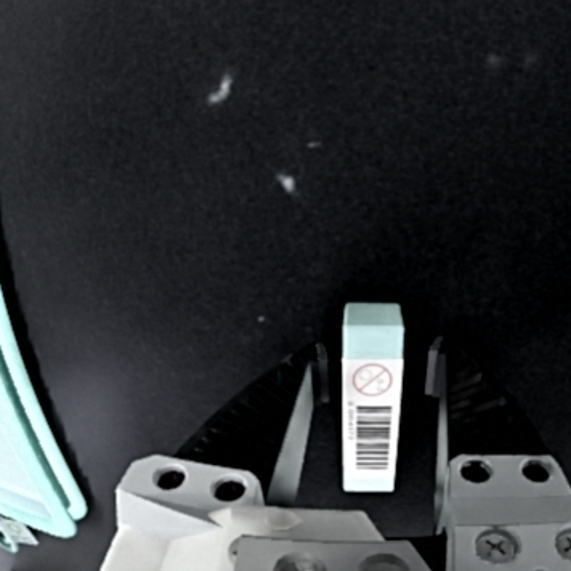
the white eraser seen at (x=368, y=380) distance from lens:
10.7 centimetres.
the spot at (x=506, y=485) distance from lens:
5.3 centimetres.
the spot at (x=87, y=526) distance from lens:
19.0 centimetres.
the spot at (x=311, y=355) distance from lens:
10.9 centimetres.
